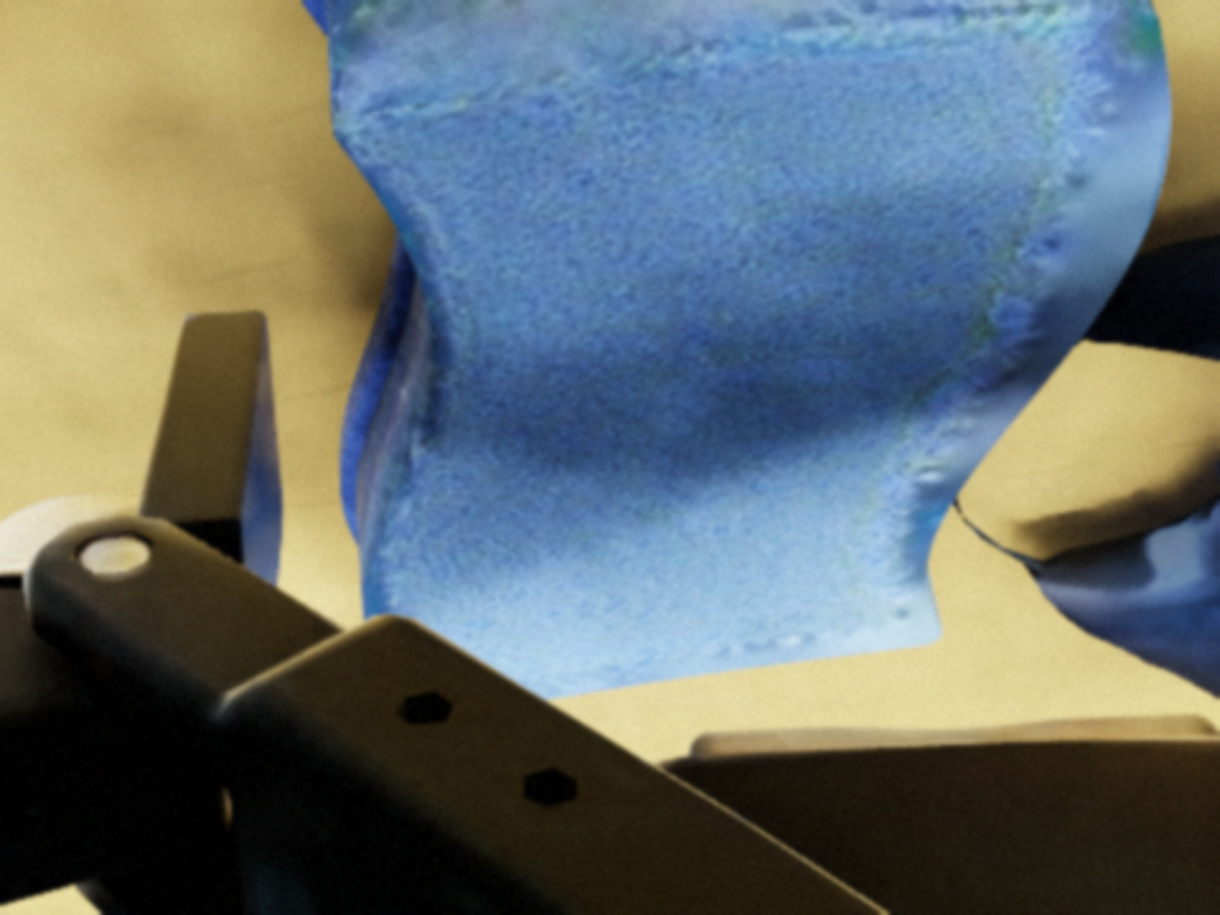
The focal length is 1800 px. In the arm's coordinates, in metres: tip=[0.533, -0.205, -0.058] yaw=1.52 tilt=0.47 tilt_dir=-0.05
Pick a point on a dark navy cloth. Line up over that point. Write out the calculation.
Dark navy cloth: pixel (1139, 613)
Where the gripper would land: (709, 223)
Offset right in the picture ~ 0.062 m
Offset up in the picture ~ -0.067 m
Picture right, in the arm's axes = (cos(yaw), sin(yaw)) = (cos(1.52), sin(1.52)) = (0.051, 0.999)
Picture up, in the arm's axes = (-sin(yaw), cos(yaw)) = (-0.999, 0.051)
Move = offset right * picture right + offset up * picture up = 0.062 * (0.051, 0.999) + (-0.067) * (-0.999, 0.051) = (0.070, 0.059) m
New position = tip + move = (0.533, -0.205) + (0.070, 0.059) = (0.603, -0.146) m
Length of the move = sqrt(0.070**2 + 0.059**2) = 0.092 m
Lined up already (within 0.02 m)? 0.092 >= 0.02, so no
